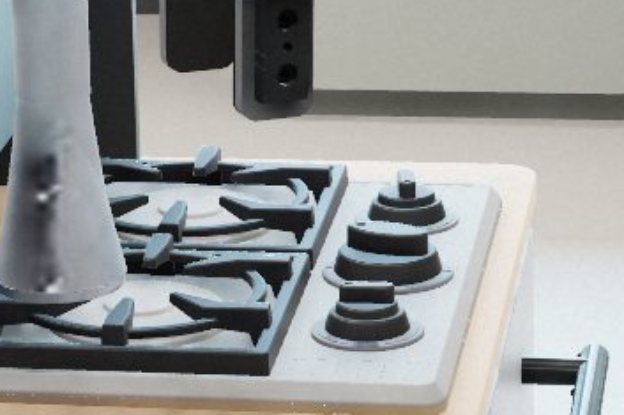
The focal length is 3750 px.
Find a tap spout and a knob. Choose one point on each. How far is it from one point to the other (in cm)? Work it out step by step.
Tap spout: pixel (55, 159), depth ≈ 132.0 cm
Knob: pixel (365, 251), depth ≈ 168.1 cm
Difference in the image plane ≈ 14.7 cm
Depth difference = 168.1 − 132.0 = 36.1 cm
Total distance = √(difference in the image plane² + depth difference²) = √(14.7² + 36.1²) = 39.0 cm
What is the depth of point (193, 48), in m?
1.119
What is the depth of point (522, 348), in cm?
177.4
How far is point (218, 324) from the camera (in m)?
1.594
